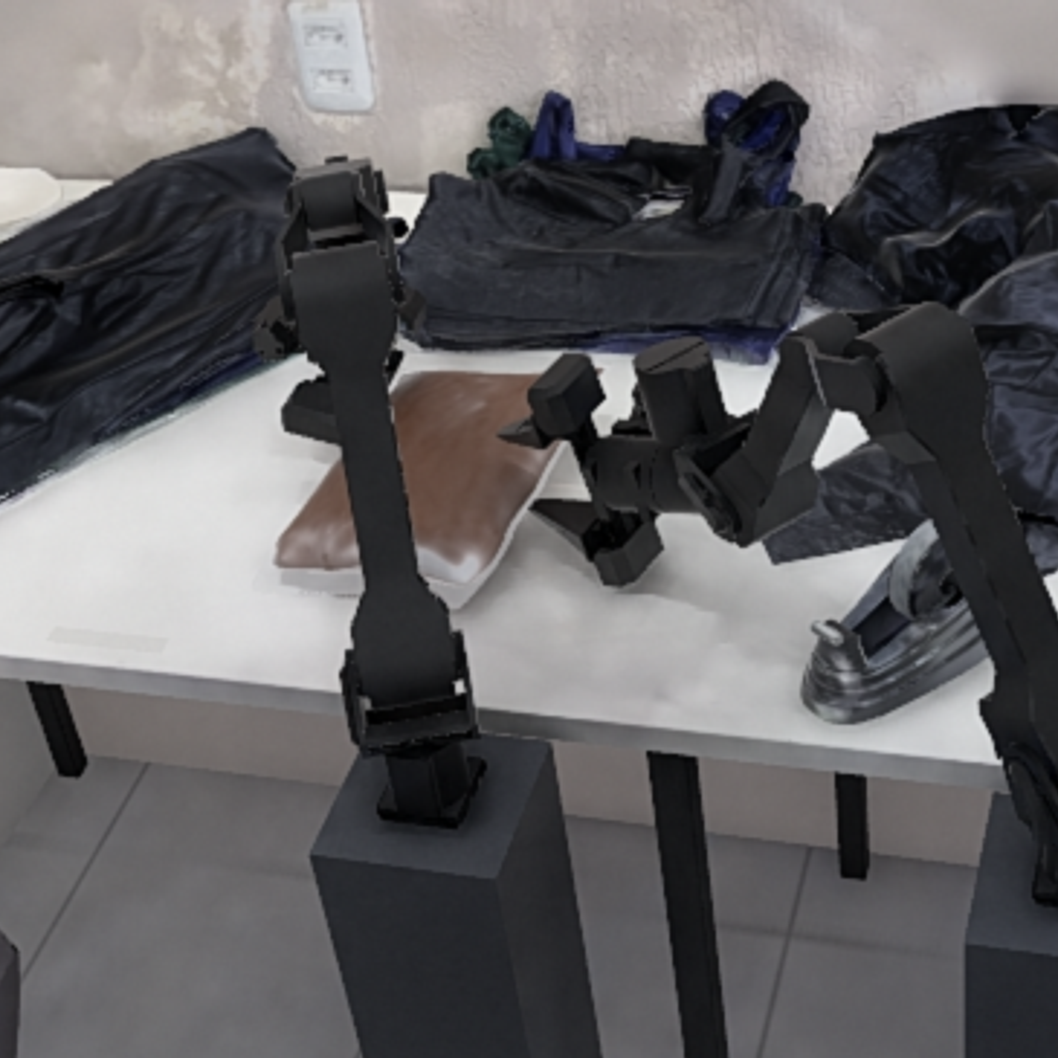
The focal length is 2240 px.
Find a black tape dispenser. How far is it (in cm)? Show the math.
Pixel: (853, 682)
Edge pixels: (856, 603), (915, 701)
Size in pixels = √((915 − 856)² + (701 − 603)²) = 114 px
True size ≈ 8.4 cm
Depth = focal length × true size ÷ size in pixels = 2240 × 8.4 ÷ 114 = 165.1 cm
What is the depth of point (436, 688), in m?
1.546
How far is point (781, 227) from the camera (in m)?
2.037
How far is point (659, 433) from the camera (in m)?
1.638
